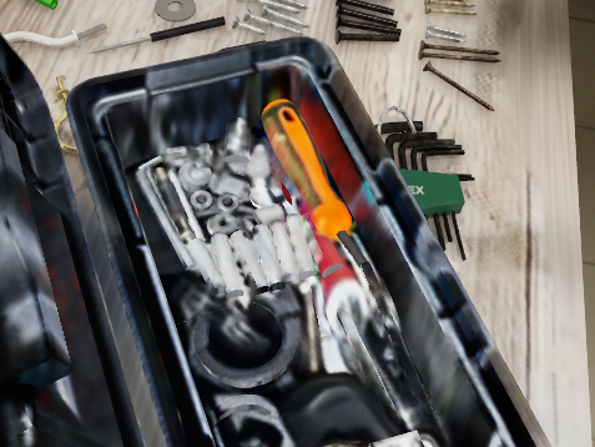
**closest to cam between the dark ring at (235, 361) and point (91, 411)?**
point (91, 411)

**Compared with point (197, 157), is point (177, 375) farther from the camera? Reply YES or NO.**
NO.

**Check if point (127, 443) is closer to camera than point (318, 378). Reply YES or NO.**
YES.

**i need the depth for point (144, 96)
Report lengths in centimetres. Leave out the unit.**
34.5

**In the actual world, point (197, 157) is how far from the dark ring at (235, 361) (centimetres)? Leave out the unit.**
10.1

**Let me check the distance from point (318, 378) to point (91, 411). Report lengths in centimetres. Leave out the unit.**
11.3

